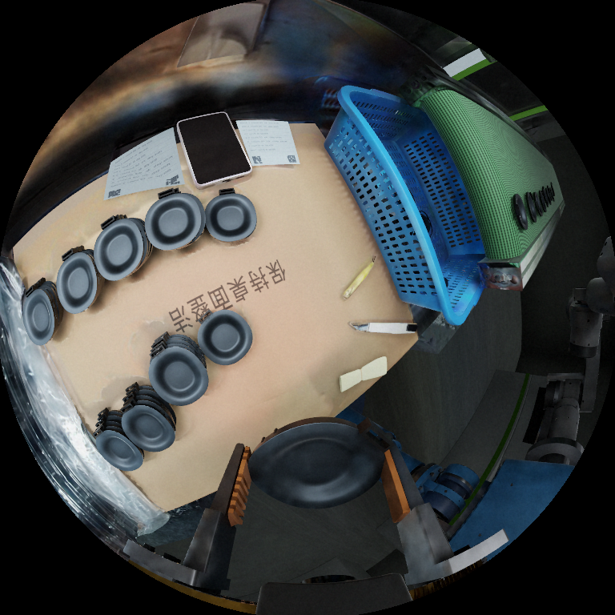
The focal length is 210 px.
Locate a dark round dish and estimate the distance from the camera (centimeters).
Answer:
[291, 461], 8.4 centimeters

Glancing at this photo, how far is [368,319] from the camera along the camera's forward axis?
33.1 cm

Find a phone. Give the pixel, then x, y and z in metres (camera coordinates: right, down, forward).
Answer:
(197,136), at (-0.150, -0.233, 0.199)

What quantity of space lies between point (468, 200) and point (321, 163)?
1.138 ft

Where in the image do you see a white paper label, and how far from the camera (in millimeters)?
(261, 136), 248 millimeters

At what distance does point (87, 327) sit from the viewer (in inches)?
6.23

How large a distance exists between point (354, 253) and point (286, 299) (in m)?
0.132

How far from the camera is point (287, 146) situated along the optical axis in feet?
0.873

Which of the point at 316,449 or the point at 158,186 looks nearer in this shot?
the point at 316,449

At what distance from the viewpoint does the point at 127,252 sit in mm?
161

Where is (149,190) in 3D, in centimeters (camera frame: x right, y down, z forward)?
(-19.7, -14.6, 18.8)

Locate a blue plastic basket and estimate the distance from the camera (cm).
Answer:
[391,171], 20.4 cm

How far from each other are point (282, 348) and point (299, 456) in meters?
0.188

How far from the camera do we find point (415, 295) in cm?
31.2

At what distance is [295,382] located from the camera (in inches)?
10.88

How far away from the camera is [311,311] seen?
0.286m

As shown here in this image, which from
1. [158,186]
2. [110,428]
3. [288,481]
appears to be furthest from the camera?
[158,186]

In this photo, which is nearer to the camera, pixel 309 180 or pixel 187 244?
pixel 187 244

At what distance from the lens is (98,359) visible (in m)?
0.164

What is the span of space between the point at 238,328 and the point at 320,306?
11.5 centimetres

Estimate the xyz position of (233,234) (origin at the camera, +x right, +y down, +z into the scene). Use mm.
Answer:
(-85, -84, 226)
